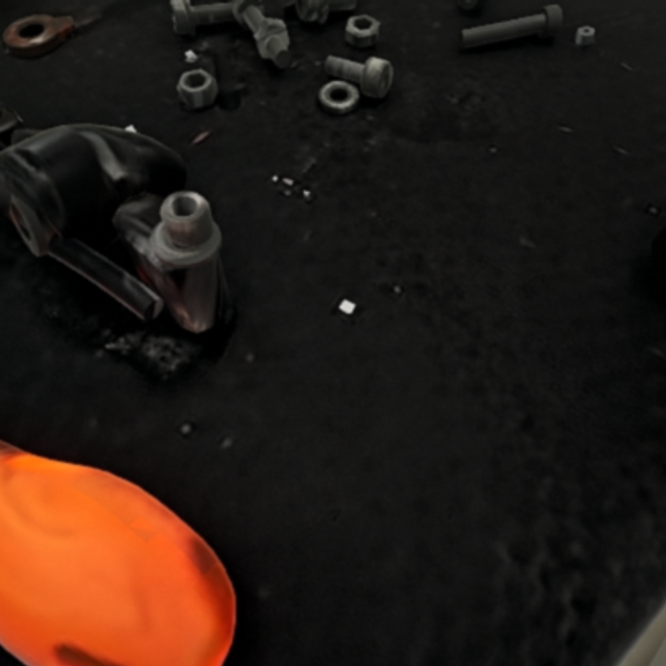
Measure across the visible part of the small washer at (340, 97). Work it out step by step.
True size ≈ 1.3 cm
Edges: (318, 97), (358, 97)
Size in the image = 358 − 318 = 40 px
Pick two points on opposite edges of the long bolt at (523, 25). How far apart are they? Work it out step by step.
True size ≈ 3.4 cm
Edges: (458, 39), (561, 18)
Size in the image = √((561 − 458)² + (39 − 18)²) = 105 px
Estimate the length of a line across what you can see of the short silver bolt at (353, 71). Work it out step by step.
True size ≈ 2.2 cm
Edges: (325, 63), (391, 82)
Size in the image = √((391 − 325)² + (82 − 63)²) = 69 px
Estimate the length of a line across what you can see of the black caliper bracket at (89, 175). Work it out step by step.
True size ≈ 3.2 cm
Edges: (42, 255), (117, 128)
Size in the image = √((117 − 42)² + (255 − 128)²) = 147 px
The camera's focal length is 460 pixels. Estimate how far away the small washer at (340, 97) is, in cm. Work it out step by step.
Depth = focal length × true size ÷ size in the image = 460 × 1.3 ÷ 40 = 14.9 cm
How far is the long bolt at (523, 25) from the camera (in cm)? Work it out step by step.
Depth = focal length × true size ÷ size in the image = 460 × 3.4 ÷ 105 = 14.9 cm
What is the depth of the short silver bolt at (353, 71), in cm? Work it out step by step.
Depth = focal length × true size ÷ size in the image = 460 × 2.2 ÷ 69 = 14.7 cm
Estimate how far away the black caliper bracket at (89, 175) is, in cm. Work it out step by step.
Depth = focal length × true size ÷ size in the image = 460 × 3.2 ÷ 147 = 10.0 cm
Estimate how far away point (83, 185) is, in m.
0.095
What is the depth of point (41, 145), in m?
0.094
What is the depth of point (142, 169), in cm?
10.4
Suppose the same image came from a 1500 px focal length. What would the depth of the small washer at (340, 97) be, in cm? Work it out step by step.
Depth = focal length × true size ÷ size in the image = 1500 × 1.3 ÷ 40 = 48.8 cm
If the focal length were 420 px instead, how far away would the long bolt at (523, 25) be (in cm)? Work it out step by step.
Depth = focal length × true size ÷ size in the image = 420 × 3.4 ÷ 105 = 13.6 cm
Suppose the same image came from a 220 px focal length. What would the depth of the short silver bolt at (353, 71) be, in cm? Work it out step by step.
Depth = focal length × true size ÷ size in the image = 220 × 2.2 ÷ 69 = 7.0 cm
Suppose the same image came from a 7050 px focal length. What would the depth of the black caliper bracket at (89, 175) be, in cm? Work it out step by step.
Depth = focal length × true size ÷ size in the image = 7050 × 3.2 ÷ 147 = 153.5 cm
